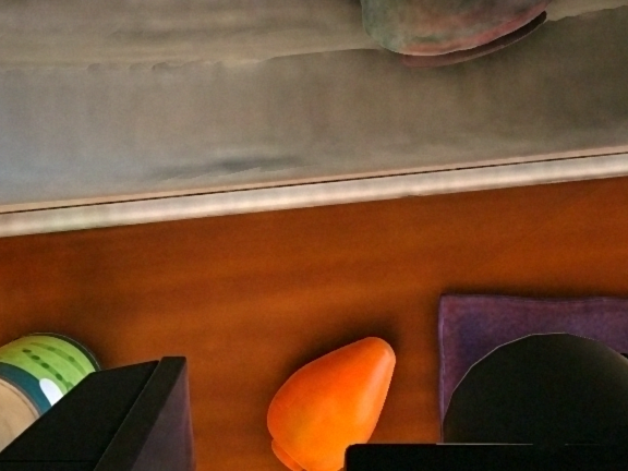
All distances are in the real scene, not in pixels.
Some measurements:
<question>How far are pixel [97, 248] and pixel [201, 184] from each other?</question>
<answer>~9.8 cm</answer>
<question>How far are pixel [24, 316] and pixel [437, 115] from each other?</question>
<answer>~16.7 cm</answer>
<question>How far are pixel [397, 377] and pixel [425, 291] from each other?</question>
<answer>~3.3 cm</answer>
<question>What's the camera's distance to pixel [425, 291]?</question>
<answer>~24.1 cm</answer>
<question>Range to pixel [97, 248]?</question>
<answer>~23.8 cm</answer>
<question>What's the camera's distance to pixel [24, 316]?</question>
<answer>~23.9 cm</answer>
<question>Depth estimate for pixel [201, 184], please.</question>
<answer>~15.6 cm</answer>
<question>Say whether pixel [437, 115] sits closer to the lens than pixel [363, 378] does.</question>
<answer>Yes</answer>
